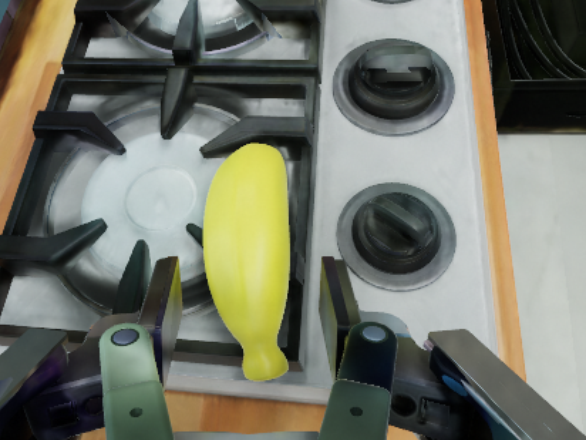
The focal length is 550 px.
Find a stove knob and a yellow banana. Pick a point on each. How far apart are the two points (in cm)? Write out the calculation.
Stove knob: pixel (396, 228), depth: about 22.2 cm
Yellow banana: pixel (243, 279), depth: about 18.8 cm
Offset across the image: about 6.2 cm
Depth offset = 22.2 - 18.8 = 3.4 cm
Total distance = sqrt(offset across the image^2 + depth offset^2) = sqrt(6.2^2 + 3.4^2) = 7.1 cm
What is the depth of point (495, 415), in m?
0.111
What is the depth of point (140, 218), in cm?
24.7
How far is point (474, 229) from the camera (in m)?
0.235
